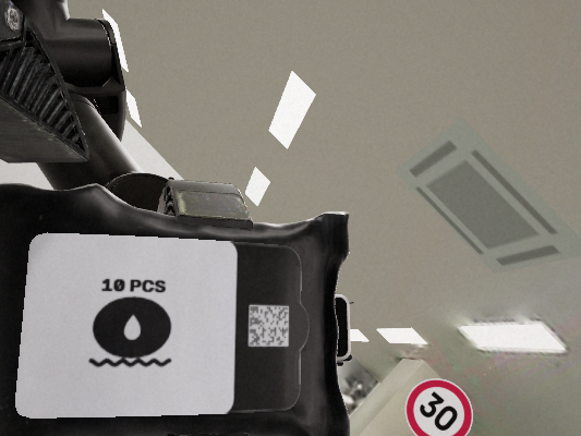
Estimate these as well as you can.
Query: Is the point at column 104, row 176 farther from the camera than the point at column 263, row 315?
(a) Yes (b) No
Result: a
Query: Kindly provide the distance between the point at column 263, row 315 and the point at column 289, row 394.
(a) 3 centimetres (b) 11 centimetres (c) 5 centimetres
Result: a
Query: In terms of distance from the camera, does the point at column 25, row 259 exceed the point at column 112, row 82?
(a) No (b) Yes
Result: a
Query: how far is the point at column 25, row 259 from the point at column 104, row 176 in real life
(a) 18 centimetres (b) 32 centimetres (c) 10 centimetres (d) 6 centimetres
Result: b
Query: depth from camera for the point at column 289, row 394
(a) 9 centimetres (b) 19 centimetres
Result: b
